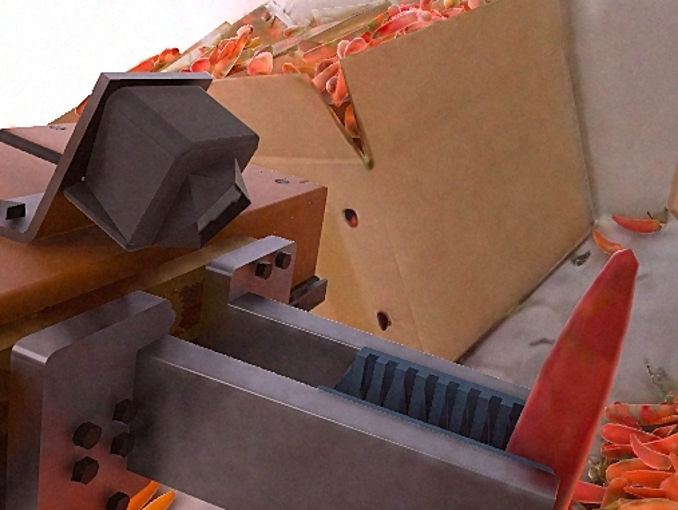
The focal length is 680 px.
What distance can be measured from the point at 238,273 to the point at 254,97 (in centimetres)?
35.4

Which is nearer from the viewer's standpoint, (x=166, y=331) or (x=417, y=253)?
(x=166, y=331)

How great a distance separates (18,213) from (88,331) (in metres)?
0.039

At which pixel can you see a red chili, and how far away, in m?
(585, 360), 0.096 m

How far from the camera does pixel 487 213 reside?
1.799ft

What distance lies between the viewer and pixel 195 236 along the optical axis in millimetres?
124

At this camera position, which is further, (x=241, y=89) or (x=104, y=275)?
(x=241, y=89)

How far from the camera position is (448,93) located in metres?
0.487

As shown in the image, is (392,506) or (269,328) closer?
(392,506)

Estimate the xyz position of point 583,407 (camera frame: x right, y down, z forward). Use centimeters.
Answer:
(3.7, 2.3, 9.9)

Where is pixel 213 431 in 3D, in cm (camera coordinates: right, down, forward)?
(-2.0, 2.9, 11.7)

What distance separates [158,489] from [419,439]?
506 mm

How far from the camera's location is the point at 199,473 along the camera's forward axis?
0.121 meters

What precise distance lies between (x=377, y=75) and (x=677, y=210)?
24.7 cm

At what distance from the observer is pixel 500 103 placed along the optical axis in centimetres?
53.4

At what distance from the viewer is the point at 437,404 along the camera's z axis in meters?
0.123

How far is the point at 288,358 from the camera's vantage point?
0.454 ft

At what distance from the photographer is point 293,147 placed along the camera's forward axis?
499 mm
